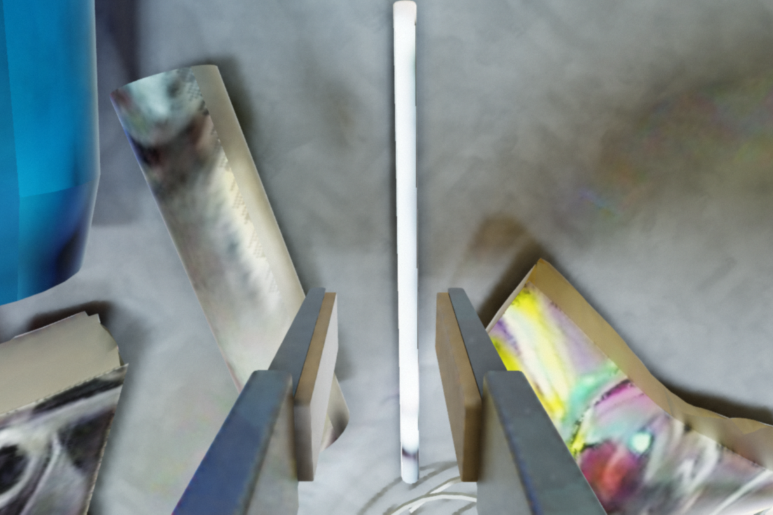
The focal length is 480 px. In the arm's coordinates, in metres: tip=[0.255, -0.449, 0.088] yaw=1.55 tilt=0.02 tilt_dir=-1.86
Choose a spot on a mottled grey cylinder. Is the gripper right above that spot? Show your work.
Mottled grey cylinder: pixel (254, 269)
Spot straight below the gripper: (388, 249)
Error right in the image ≈ -0.043 m
Error up in the image ≈ 0.006 m, ignoring height (the point only appears below the landing spot because of the viewpoint)
Image right, in the arm's axes = (cos(yaw), sin(yaw)) = (cos(1.55), sin(1.55)) = (0.021, 1.000)
Image up, in the arm's axes = (-sin(yaw), cos(yaw)) = (-1.000, 0.021)
Move = error right × image right + error up × image up = -0.043 × (0.021, 1.000) + 0.006 × (-1.000, 0.021) = (-0.007, -0.043) m
Goal = tip + move = (0.255, -0.449) + (-0.007, -0.043) = (0.248, -0.492) m
Distance to move = √((-0.007)² + (-0.043)²) = 0.044 m
Lined up (within 0.02 m)? 0.044 ≥ 0.02, so no
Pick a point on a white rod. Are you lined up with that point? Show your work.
White rod: pixel (405, 51)
Spot straight below the gripper: (388, 249)
Error right in the image ≈ 0.005 m
Error up in the image ≈ 0.076 m
Image right, in the arm's axes = (cos(yaw), sin(yaw)) = (cos(1.55), sin(1.55)) = (0.021, 1.000)
Image up, in the arm's axes = (-sin(yaw), cos(yaw)) = (-1.000, 0.021)
Move = error right × image right + error up × image up = 0.005 × (0.021, 1.000) + 0.076 × (-1.000, 0.021) = (-0.076, 0.007) m
Goal = tip + move = (0.255, -0.449) + (-0.076, 0.007) = (0.179, -0.442) m
Distance to move = √((-0.076)² + 0.007²) = 0.076 m
Lined up (within 0.02 m)? 0.076 ≥ 0.02, so no
